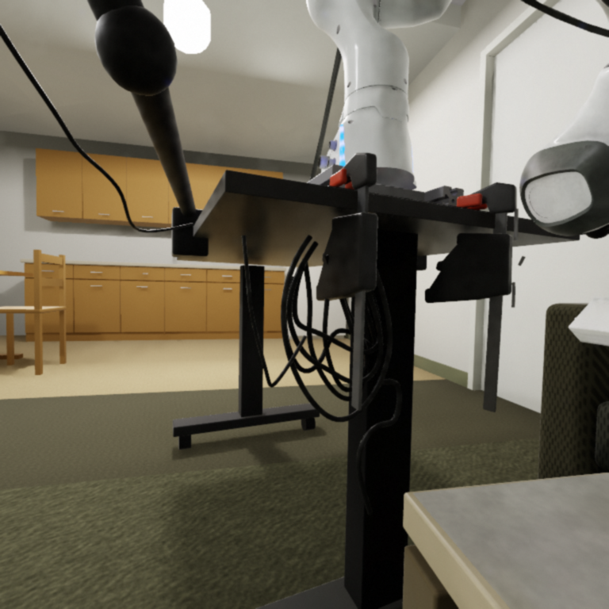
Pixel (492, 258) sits 0.487 meters from the camera.
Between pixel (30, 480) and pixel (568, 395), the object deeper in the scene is pixel (30, 480).
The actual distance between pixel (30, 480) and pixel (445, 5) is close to 1.628 meters.
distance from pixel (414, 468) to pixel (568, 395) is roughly 0.615 meters
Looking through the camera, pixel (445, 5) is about 0.573 meters away.
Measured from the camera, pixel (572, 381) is 0.762 meters away.
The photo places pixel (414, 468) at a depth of 1.206 meters.
